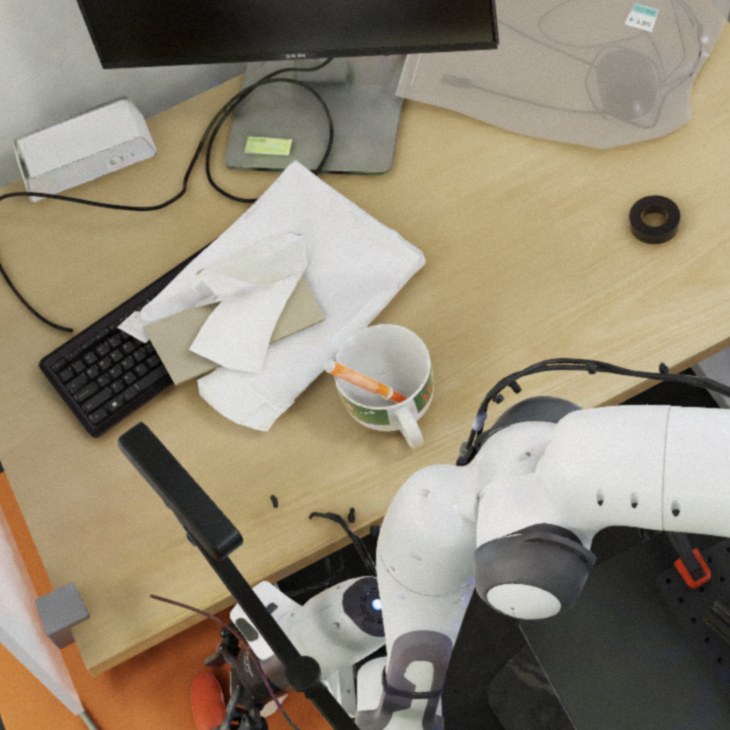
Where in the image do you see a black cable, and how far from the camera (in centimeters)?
[253, 86], 216.3 centimeters

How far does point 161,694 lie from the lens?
6.377 ft

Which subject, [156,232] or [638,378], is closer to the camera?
[638,378]

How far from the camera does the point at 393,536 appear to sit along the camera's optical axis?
1.48 m

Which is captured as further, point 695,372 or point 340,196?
point 695,372

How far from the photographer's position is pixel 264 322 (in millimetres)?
1948

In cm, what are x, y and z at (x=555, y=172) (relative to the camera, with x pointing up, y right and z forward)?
(26.0, 25.7, 207.1)

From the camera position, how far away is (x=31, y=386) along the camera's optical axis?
79.51 inches

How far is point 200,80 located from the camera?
2312 millimetres

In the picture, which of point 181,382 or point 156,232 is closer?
point 181,382

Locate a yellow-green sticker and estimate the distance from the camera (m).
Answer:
[251, 143], 2.154 m

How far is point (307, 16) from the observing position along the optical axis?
194.7 centimetres

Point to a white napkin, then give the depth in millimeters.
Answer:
(257, 294), 1957 millimeters

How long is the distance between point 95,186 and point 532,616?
106.8 centimetres

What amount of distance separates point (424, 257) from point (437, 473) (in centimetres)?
58.2

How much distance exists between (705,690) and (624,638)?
0.329 ft

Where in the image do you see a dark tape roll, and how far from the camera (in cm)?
(672, 222), 198.1 cm

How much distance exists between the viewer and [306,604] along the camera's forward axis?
1.71 metres

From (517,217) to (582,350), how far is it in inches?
8.81

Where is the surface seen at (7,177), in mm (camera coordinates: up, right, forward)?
(280, -534, 2288)

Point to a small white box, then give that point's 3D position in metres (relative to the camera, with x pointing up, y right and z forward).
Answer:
[80, 150], at (0.299, -0.396, 2.134)

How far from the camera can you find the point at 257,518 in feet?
6.15
